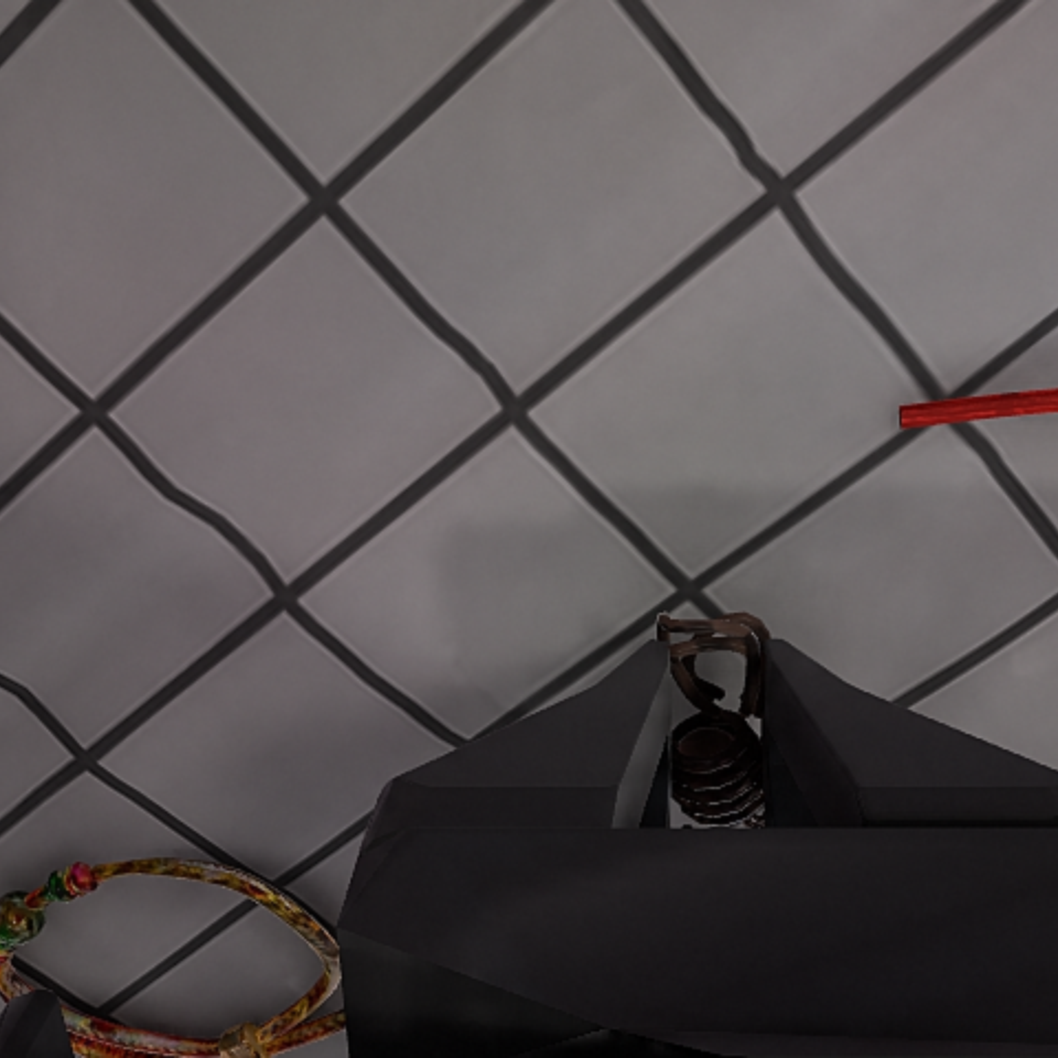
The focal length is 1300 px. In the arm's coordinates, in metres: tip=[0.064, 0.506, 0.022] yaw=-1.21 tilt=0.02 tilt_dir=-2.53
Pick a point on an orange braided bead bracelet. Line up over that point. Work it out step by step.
Orange braided bead bracelet: at (9, 922)
Going straight down, the gripper lands at: (713, 606)
Offset right in the image ≈ -0.117 m
Offset up in the image ≈ -0.056 m
Image right, in the arm's axes = (cos(yaw), sin(yaw)) = (cos(-1.21), sin(-1.21)) = (0.353, -0.936)
Image up, in the arm's axes = (-sin(yaw), cos(yaw)) = (0.936, 0.353)
Move = offset right * image right + offset up * image up = -0.117 * (0.353, -0.936) + (-0.056) * (0.936, 0.353) = (-0.094, 0.090) m
Target = tip + move = (0.064, 0.506) + (-0.094, 0.090) = (-0.030, 0.596) m
Distance to move = sqrt((-0.094)^2 + 0.090^2) = 0.130 m
Already lined up (within 0.02 m)? 0.130 >= 0.02, so no
